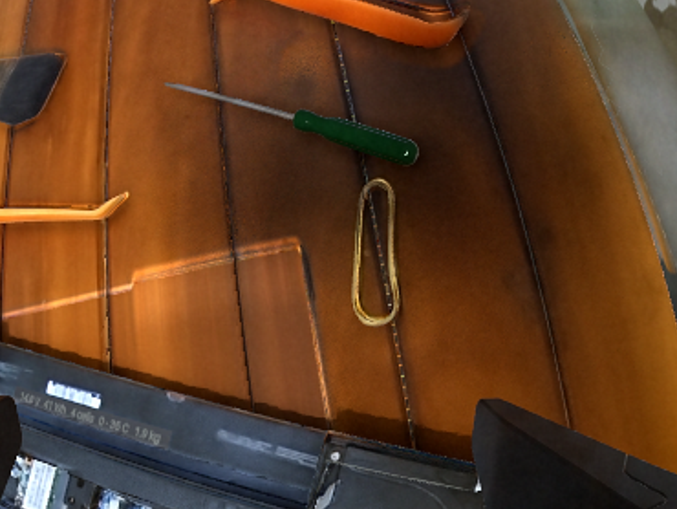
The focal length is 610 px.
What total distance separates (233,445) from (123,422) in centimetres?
6.3

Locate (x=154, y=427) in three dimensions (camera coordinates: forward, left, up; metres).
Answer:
(0.296, 0.095, -0.089)

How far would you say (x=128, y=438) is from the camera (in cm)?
29.5

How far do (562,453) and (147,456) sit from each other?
0.263m

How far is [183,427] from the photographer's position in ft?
0.967

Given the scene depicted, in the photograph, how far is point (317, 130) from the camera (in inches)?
13.84

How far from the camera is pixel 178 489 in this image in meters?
0.264

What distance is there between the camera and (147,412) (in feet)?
0.982

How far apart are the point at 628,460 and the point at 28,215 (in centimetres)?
36.7

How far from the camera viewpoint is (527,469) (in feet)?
0.270

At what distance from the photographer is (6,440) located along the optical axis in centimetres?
9.6

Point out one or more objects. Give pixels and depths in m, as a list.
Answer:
- green handled screwdriver (357,141): 0.341 m
- yellow paint brush (6,86): 0.395 m

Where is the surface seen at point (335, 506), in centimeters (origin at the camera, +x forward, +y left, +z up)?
(26.1, 0.0, -11.4)

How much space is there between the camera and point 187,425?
11.61 inches
